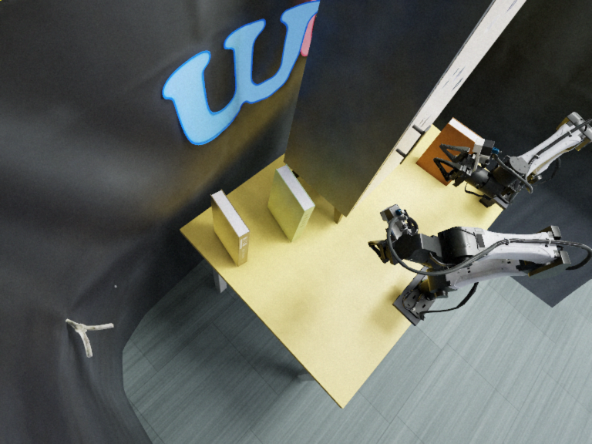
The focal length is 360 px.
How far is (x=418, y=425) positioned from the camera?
1820mm

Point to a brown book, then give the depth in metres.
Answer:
[223, 218], 1.057 metres

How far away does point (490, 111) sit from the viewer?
1.91 meters

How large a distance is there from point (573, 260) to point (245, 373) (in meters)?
2.03

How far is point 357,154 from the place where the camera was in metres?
1.00

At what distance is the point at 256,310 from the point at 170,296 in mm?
881

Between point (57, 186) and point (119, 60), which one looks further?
point (57, 186)

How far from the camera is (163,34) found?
674 mm

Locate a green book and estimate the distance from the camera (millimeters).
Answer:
(298, 209), 1105 millimeters

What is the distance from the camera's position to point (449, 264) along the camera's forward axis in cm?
78.1

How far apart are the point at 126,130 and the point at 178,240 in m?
0.81

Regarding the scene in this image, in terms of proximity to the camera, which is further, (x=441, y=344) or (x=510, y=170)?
(x=441, y=344)

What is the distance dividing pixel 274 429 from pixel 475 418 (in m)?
1.06

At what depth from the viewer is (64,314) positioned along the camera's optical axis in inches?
34.60

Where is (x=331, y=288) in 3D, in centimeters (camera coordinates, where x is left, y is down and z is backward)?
(-12.5, 23.7, -126.5)

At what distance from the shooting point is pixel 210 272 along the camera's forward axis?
1.98 meters

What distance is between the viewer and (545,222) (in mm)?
2140

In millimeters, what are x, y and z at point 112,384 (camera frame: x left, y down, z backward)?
(756, 670, -1469)
